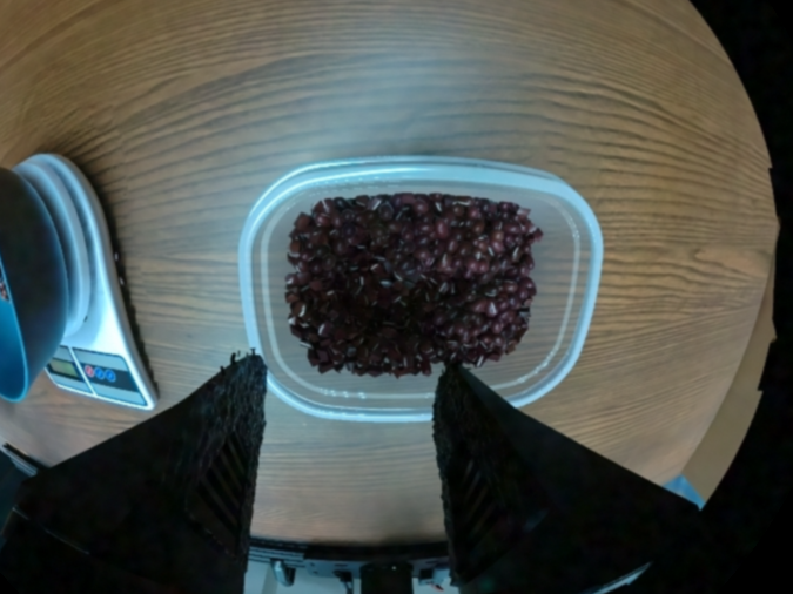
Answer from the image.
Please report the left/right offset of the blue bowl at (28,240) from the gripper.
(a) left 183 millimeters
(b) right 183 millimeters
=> a
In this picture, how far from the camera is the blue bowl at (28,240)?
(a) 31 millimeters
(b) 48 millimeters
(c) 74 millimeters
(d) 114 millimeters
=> d
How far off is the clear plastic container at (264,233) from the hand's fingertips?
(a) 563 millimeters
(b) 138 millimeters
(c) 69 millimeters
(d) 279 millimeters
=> c
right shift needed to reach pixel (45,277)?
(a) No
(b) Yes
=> a
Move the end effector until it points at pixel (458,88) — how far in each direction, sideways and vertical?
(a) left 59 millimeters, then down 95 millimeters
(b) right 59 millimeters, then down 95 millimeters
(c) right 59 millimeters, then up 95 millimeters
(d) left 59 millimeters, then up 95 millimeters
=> c
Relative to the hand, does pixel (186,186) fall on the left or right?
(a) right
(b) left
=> b
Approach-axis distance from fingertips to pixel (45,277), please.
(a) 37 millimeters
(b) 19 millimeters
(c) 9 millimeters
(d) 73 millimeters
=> a
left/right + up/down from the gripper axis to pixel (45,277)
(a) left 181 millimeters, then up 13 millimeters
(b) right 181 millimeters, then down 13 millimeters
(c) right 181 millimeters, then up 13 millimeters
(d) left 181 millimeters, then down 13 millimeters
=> a
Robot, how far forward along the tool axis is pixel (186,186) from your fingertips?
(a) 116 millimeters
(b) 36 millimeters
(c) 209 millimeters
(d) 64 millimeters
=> a
